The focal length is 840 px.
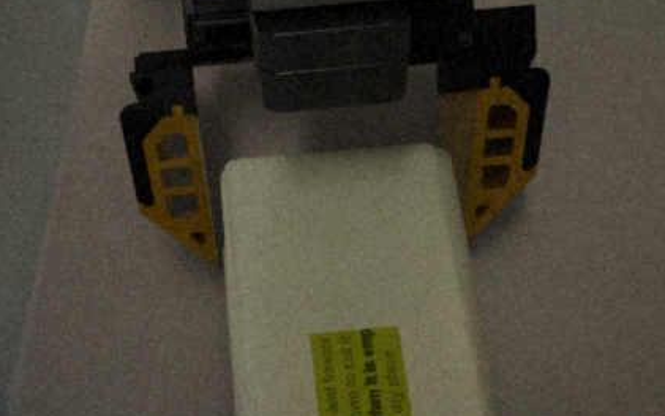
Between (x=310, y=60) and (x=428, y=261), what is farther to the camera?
(x=428, y=261)

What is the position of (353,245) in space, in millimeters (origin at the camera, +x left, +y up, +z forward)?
(-7, -12, 273)

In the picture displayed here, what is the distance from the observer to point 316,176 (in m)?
0.282

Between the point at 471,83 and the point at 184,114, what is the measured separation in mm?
104

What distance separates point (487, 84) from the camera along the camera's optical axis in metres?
0.300

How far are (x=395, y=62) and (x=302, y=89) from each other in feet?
0.086

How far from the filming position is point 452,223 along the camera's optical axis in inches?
11.44

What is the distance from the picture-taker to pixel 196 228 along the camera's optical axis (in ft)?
1.011

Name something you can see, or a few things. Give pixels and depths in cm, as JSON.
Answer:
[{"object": "white dispenser lid", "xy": [395, 331], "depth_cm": 26.2}]

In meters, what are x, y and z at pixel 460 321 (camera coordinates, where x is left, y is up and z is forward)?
(-0.040, -0.036, 0.264)

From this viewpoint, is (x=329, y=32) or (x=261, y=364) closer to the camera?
(x=329, y=32)

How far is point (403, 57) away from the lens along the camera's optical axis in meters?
0.231

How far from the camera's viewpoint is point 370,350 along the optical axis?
0.259m

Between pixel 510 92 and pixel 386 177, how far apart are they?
5.8 centimetres

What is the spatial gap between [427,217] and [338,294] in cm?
4.0

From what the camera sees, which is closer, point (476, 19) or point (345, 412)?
point (345, 412)

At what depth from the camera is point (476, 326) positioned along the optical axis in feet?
0.906

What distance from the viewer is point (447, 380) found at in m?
0.257
